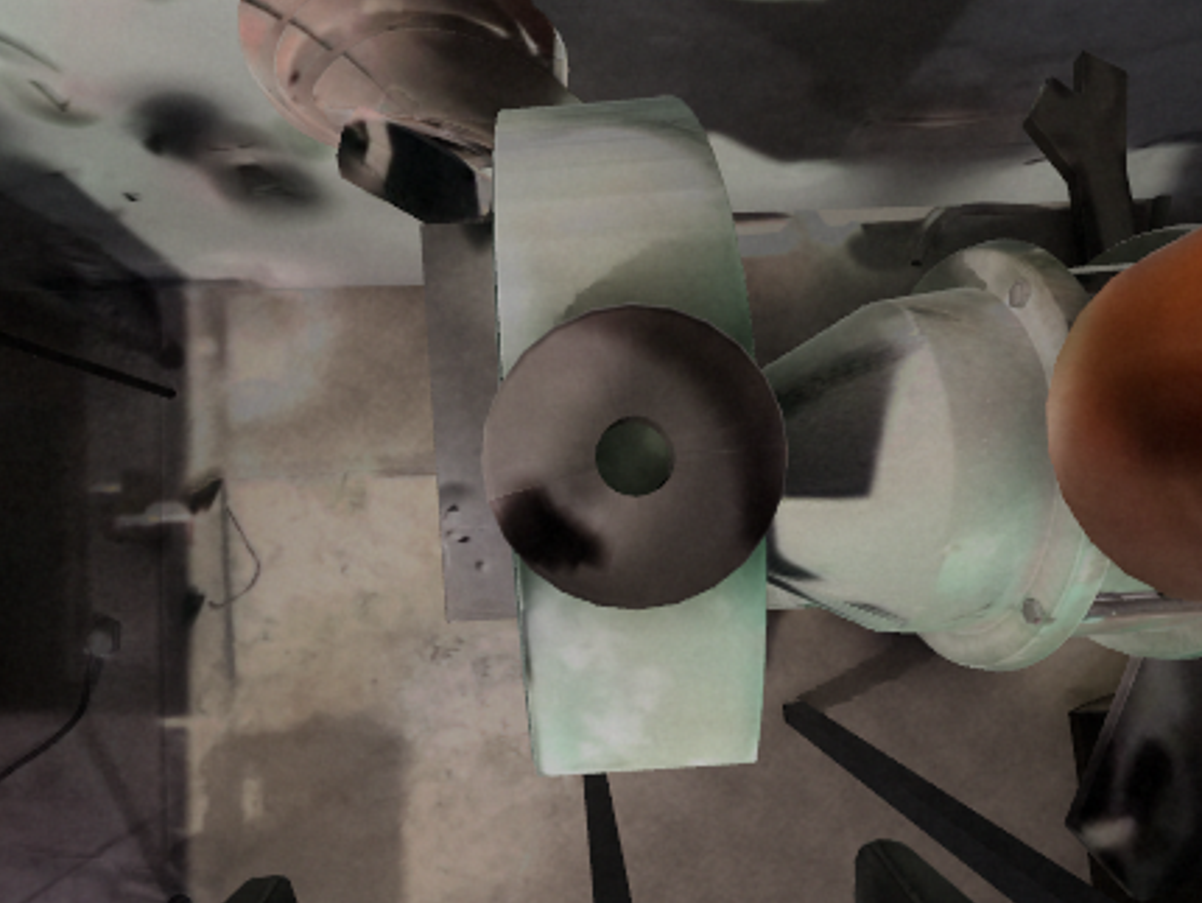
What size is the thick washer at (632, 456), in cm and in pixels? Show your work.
Actual size: about 5.3 cm
Endpoints: (514, 552), (754, 360)
Apparent size = sqrt((754 - 514)^2 + (552 - 360)^2) = 307 px
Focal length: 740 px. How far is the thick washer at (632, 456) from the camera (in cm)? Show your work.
Distance from the camera = focal length * actual size / apparent size = 740 * 5.3 / 307 = 12.8 cm
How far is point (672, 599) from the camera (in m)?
0.129
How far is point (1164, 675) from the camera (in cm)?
38.1
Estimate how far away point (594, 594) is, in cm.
12.9
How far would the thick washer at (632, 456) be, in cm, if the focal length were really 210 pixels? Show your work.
Distance from the camera = focal length * actual size / apparent size = 210 * 5.3 / 307 = 3.6 cm
